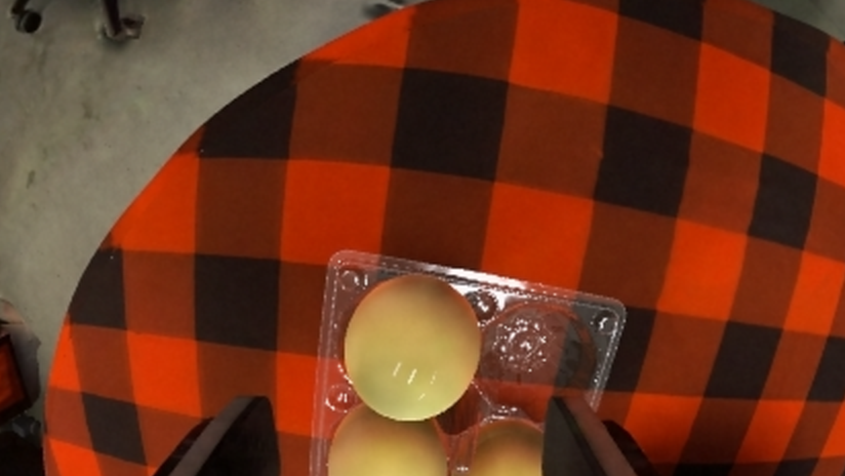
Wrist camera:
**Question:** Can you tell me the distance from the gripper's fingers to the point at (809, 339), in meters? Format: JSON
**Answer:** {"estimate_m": 0.225}

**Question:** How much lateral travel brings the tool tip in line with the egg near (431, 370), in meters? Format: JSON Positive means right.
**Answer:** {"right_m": 0.005}

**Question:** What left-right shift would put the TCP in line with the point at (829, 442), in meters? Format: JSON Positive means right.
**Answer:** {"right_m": 0.255}

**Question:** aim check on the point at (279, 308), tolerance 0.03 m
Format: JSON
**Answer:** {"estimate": false}

